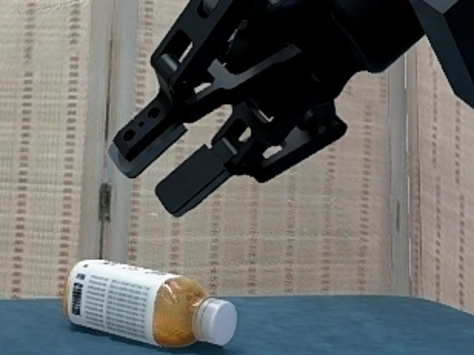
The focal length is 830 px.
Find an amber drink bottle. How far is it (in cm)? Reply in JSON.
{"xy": [116, 303], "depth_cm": 75.4}
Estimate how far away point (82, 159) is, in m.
1.07
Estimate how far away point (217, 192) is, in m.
1.14
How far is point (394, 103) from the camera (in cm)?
130.1
